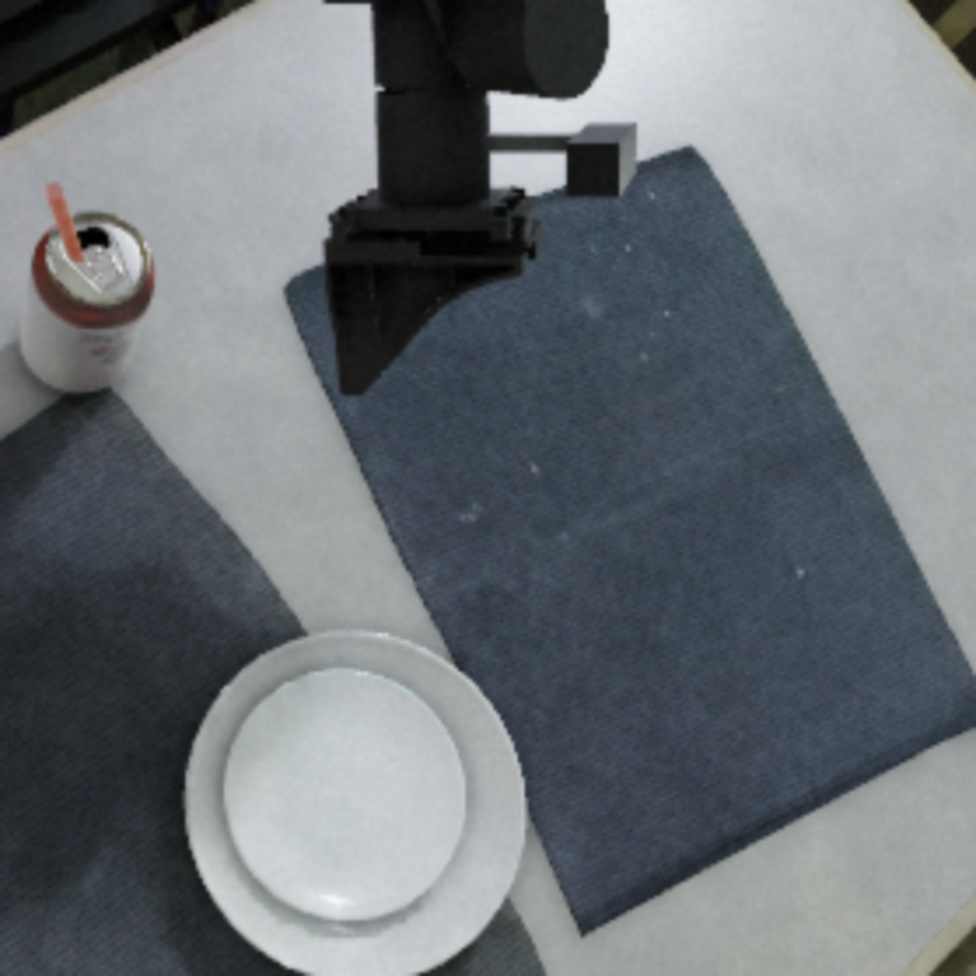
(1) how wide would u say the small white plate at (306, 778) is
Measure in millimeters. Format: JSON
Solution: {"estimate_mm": 138}
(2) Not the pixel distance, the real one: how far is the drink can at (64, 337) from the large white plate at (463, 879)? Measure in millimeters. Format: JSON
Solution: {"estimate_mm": 375}
